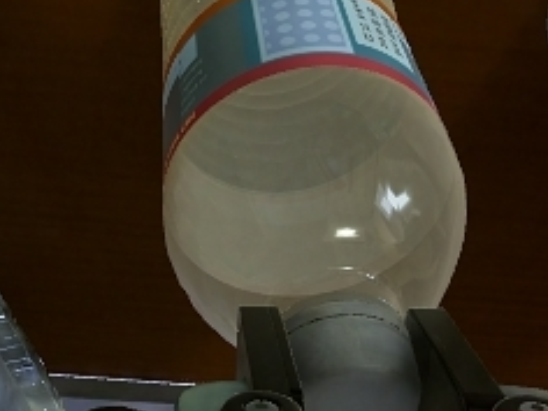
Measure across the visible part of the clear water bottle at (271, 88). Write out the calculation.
Physical size ≈ 5.7 cm
Endpoints: (162, 104), (417, 68)
Apparent size = sqrt((417 - 162)^2 + (104 - 68)^2) = 258 px
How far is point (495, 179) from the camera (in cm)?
37.5
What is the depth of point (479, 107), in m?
0.352
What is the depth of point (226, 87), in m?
0.187
